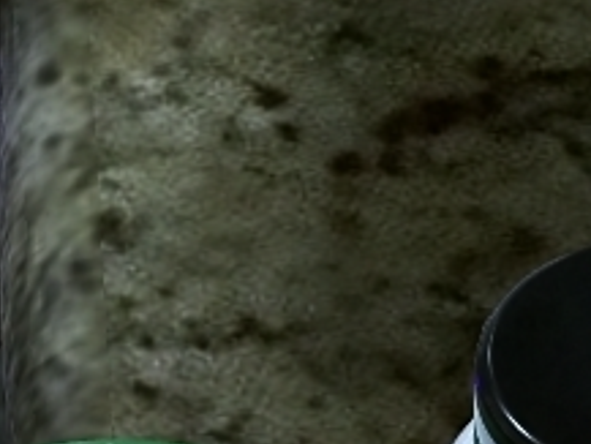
1. From the camera's point of view, is the point at <526, 390> or the point at <104, 437> farther away?
point at <104, 437>
2. Checking: how far is the point at <513, 222> from the point at <221, 113>? In millimetres, please. Digits only.
47
3. How much distance separates the camera from the point at <401, 202>? In millimetres, please. Digits only.
786
4. Distance of the point at <221, 113> from the lens? In millimetres, please. Digits only.
801
5. From this vantage point, how far off is the point at <382, 164>? In millimetres, please. Digits only.
792
6. Let me know the depth of the point at <513, 222>. In millimetres, please. Digits only.
783
7. From this vantage point, how far off is the point at <328, 360>? In millimetres, please. Digits only.
763
